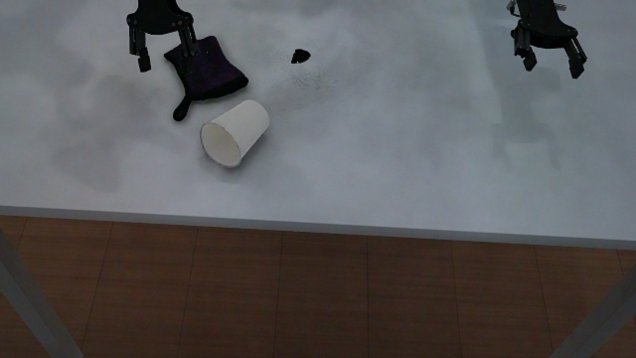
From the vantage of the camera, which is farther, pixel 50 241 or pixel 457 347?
pixel 50 241

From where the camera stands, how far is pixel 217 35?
109.0 cm

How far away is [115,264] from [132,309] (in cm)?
13.6

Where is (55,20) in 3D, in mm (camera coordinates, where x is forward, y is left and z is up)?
(1091, 432, 261)

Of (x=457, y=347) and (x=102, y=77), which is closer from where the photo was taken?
(x=102, y=77)

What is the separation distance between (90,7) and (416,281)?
3.295ft

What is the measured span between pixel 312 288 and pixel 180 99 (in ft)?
2.551

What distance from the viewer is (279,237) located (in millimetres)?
1728

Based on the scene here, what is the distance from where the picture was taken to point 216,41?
1.063 metres

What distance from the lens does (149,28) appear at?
86.8 cm

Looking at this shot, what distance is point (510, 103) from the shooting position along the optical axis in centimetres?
103.4

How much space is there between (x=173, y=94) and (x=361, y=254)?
33.07 inches

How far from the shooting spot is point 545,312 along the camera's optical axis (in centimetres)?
164.1

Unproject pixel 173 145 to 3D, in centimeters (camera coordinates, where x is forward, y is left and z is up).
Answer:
(95.3, 20.8, 4.8)

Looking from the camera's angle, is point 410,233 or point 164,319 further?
point 164,319

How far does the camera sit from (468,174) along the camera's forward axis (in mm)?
950

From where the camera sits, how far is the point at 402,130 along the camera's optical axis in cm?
99.1

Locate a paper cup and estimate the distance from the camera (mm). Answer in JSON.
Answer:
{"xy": [230, 129], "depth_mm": 888}
